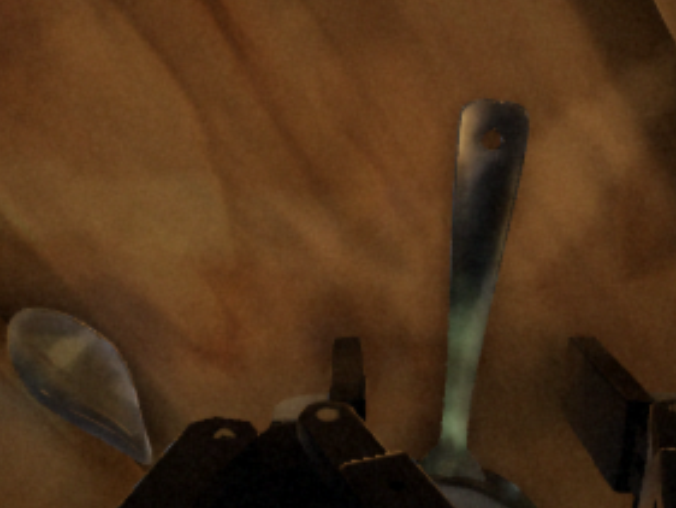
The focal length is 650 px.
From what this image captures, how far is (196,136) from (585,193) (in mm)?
100

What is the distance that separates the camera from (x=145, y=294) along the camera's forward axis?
17.7 centimetres

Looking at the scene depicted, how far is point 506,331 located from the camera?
0.578ft

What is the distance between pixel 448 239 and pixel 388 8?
58mm

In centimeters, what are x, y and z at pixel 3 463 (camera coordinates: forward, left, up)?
(14.9, 7.7, -4.9)

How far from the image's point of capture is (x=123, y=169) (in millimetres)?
168

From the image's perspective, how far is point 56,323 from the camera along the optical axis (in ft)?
0.537

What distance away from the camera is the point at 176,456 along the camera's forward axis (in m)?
0.108

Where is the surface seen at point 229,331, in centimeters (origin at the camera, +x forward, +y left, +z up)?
(17.9, 3.0, -2.2)

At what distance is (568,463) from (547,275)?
0.060 meters

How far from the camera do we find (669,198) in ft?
0.544

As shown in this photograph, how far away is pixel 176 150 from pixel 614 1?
0.112 m

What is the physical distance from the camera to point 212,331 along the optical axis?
17.9 cm

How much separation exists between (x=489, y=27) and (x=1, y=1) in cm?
11.5

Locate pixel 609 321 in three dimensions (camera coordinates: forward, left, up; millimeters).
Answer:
(175, -75, -19)

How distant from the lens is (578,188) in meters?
0.166

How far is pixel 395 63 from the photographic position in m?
0.160
